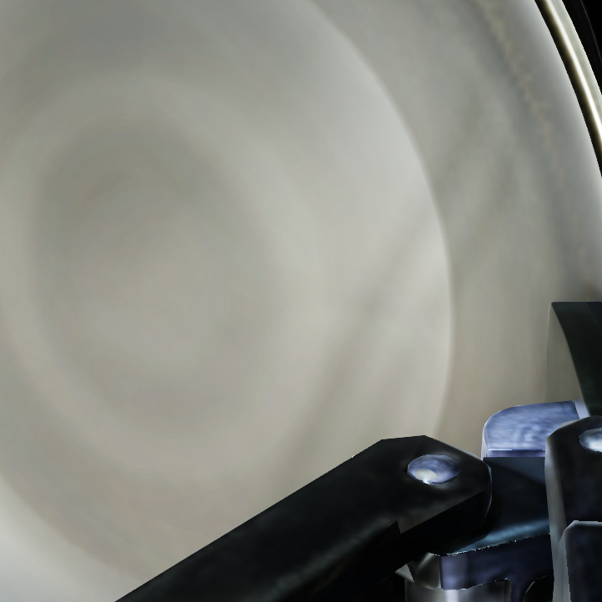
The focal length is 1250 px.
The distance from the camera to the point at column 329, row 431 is twenty-two centimetres.
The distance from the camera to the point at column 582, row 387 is fourteen centimetres.
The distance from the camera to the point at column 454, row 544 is twelve centimetres.
